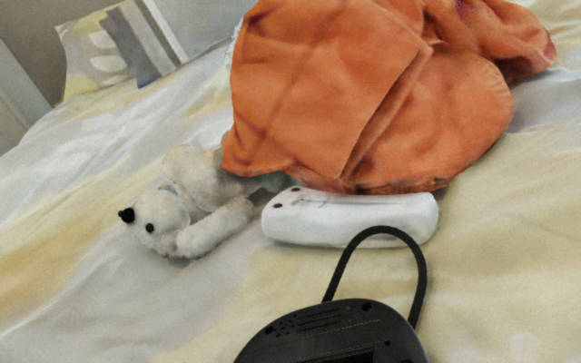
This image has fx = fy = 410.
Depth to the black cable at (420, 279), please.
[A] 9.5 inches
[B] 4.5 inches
A
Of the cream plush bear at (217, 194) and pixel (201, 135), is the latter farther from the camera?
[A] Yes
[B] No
A
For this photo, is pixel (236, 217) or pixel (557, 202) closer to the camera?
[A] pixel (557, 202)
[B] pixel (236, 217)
A
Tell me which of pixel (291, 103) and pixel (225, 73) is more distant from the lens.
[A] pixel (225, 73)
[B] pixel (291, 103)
A
